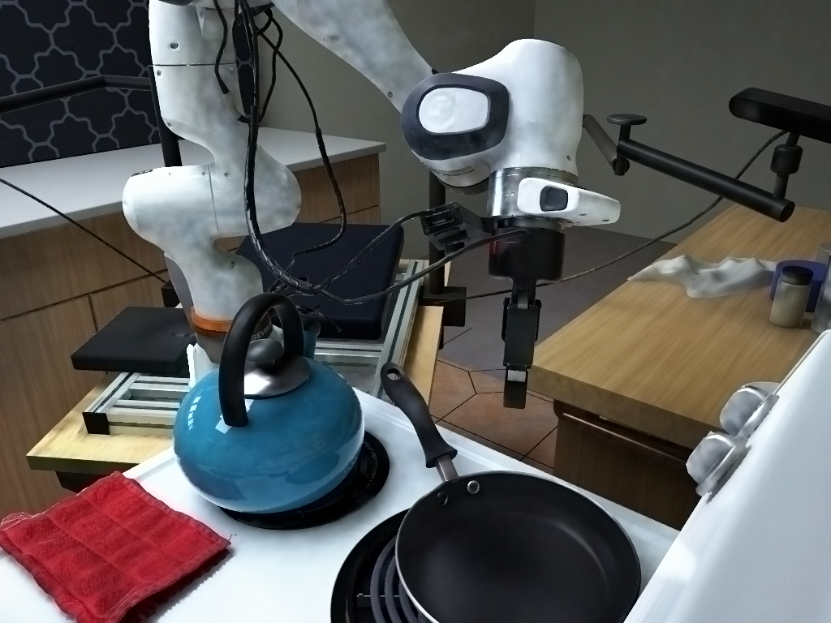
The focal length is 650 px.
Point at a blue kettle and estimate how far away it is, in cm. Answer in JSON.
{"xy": [226, 462], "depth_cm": 60.4}
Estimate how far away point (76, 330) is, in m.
1.691
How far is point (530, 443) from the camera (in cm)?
229.4
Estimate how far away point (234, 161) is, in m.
0.916
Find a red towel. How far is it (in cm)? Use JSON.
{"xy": [90, 567], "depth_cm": 58.6}
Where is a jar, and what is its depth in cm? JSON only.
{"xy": [799, 285], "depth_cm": 101.0}
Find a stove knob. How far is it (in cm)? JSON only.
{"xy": [699, 465], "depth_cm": 43.3}
